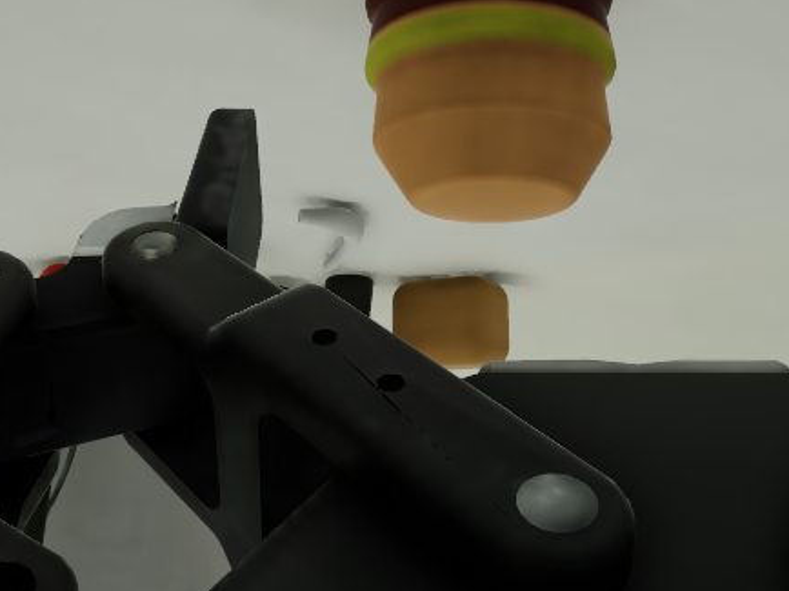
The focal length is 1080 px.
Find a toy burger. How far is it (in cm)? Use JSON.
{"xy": [497, 33], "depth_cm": 20.6}
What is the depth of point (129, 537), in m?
1.836
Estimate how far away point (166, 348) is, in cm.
11.9
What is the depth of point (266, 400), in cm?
9.6
